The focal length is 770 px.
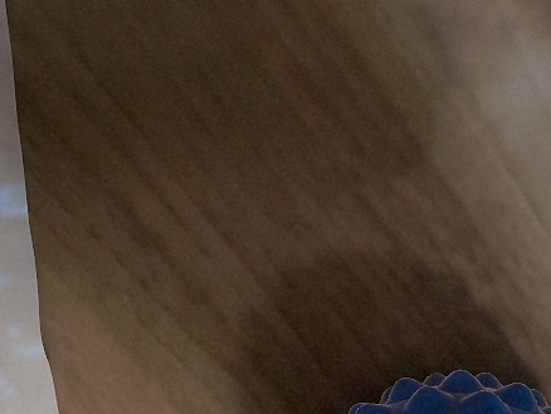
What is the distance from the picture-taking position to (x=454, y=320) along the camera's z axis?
0.534ft

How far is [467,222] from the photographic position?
155 mm

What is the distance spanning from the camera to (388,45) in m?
0.14

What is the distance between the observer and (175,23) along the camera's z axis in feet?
0.47

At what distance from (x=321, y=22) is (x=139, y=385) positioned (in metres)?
0.09

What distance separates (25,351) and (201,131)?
2.40 inches

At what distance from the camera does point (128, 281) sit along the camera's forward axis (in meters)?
0.16

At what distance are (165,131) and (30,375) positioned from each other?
0.06m

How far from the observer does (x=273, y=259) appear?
16.0cm

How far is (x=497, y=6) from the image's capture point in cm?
13.9

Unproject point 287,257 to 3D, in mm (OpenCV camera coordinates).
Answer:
(3, 10, 159)

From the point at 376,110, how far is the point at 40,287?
0.08 metres

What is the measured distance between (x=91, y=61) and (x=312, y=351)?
0.07 meters

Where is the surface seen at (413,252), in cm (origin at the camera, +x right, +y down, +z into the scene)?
(2.8, 0.9, 15.8)

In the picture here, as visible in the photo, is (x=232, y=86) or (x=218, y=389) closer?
(x=232, y=86)

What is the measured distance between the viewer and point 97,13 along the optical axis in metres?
0.14

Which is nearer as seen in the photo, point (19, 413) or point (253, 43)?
point (253, 43)

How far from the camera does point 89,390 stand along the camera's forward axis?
0.17 meters

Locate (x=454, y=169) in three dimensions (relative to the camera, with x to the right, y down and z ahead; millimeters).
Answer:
(36, -7, 151)
